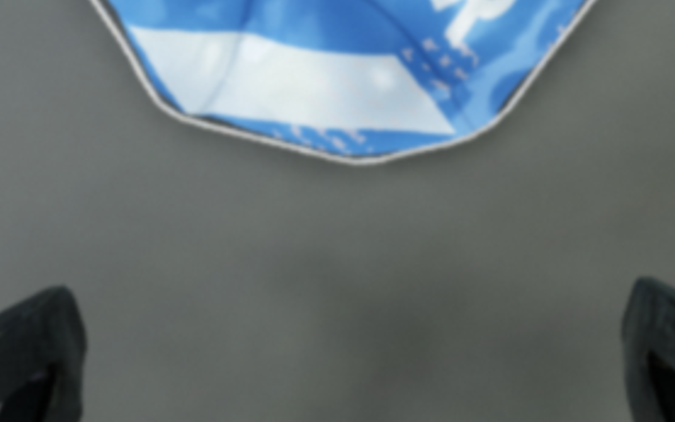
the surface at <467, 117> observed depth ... 12.3 centimetres
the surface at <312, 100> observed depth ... 12.1 centimetres
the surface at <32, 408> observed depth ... 9.4 centimetres
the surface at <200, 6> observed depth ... 11.3 centimetres
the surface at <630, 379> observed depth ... 9.6 centimetres
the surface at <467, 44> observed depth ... 11.1 centimetres
